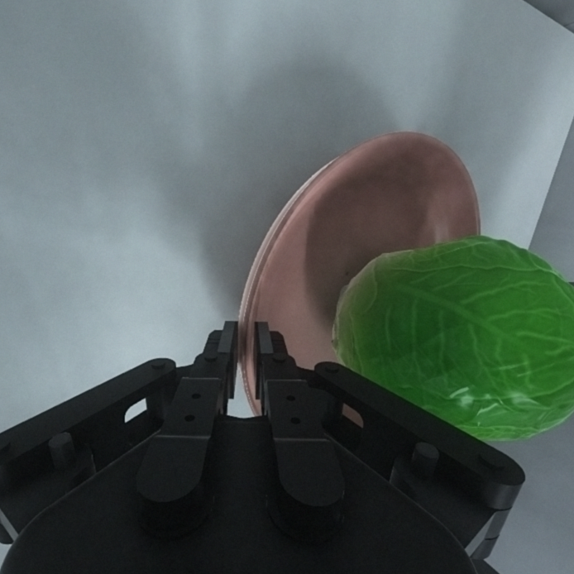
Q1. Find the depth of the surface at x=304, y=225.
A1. About 17 centimeters from the camera.

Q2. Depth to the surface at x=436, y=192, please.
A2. I'd say 22 centimeters.

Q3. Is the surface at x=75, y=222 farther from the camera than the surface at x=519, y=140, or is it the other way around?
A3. The surface at x=519, y=140, I'd say.

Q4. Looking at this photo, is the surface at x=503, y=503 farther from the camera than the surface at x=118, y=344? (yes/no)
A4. no

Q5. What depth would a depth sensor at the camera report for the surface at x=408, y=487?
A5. Close to 7 centimeters.

